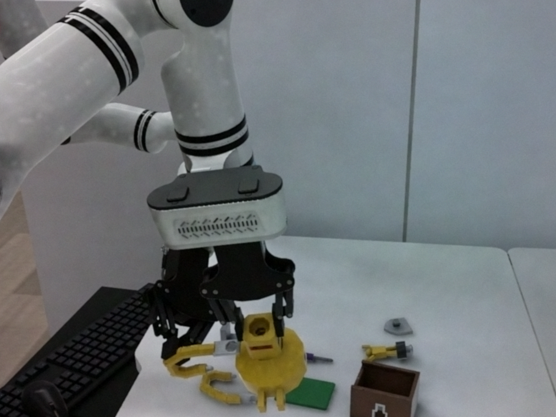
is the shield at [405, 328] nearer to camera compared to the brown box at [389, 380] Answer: no
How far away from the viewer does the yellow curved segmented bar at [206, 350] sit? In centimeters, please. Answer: 66
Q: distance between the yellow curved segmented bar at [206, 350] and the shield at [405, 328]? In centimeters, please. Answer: 43
